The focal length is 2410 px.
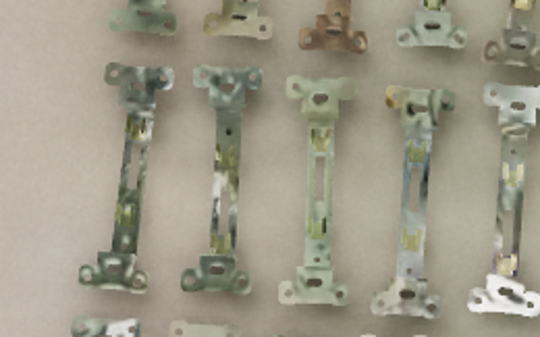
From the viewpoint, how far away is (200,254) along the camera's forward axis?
3.434 feet

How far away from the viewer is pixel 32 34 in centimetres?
110.0

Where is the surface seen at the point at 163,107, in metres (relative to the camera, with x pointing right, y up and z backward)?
(-0.048, 0.028, -1.088)

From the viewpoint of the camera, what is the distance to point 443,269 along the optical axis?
41.85 inches

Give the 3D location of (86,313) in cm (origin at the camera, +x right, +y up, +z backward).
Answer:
(-8.1, -6.4, -106.7)

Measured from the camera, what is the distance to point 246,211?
1074 mm

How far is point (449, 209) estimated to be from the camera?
1.070m

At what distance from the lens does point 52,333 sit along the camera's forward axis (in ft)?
3.494

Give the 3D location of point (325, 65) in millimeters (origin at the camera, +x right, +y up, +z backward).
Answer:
(25, 46, -1089)

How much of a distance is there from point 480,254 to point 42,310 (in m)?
0.195

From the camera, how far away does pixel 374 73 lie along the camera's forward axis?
1.087 meters

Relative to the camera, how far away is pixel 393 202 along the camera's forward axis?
42.19 inches

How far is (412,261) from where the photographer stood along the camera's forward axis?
1.063 meters
